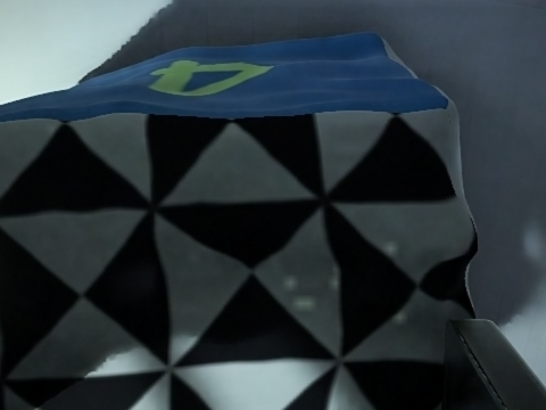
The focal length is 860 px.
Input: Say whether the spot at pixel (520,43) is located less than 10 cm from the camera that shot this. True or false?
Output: False.
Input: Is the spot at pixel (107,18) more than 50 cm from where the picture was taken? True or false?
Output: False.
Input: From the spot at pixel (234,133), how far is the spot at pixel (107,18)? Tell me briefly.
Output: Roughly 9.0 cm in a straight line.
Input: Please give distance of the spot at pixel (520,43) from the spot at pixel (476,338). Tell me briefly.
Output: Around 11.1 cm, point to point.
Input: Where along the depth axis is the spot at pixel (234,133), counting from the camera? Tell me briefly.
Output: 12.7 cm, roughly.
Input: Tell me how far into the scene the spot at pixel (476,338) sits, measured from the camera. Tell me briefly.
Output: Roughly 11.5 cm.
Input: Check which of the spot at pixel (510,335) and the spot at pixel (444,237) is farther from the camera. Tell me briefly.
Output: The spot at pixel (510,335).
